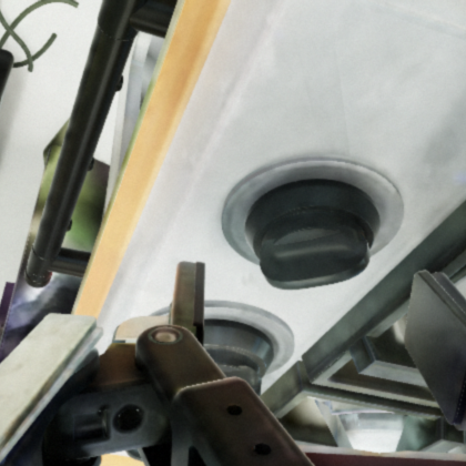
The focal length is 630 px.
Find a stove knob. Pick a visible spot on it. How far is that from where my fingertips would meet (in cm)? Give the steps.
Where the fingertips would meet: pixel (303, 289), depth ≈ 17.0 cm
Stove knob: pixel (336, 230), depth ≈ 16.1 cm
Forward = object depth − fingertip depth = 16.1 − 17.0 = -0.9 cm
Right of the fingertips ≈ 0.7 cm
Down from the fingertips ≈ -1.6 cm
Distance = √(forward² + right² + down²) = √((-0.9)² + 0.7² + (-1.6)²) = 2.0 cm
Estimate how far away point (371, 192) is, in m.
0.166
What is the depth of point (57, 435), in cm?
11.6
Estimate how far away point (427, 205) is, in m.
0.172
